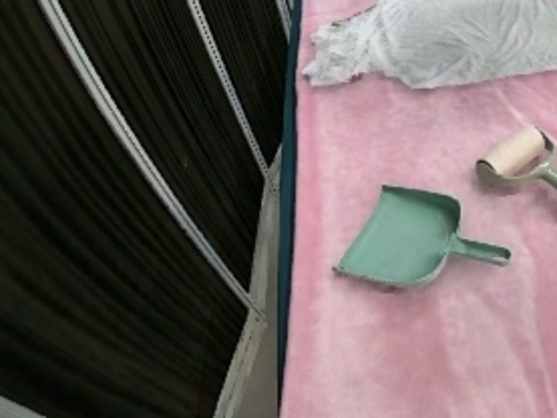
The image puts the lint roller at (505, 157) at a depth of 47.2 centimetres.
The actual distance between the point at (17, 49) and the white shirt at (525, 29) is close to 93.7 centimetres.
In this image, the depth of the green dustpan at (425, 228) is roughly 49.5 centimetres.
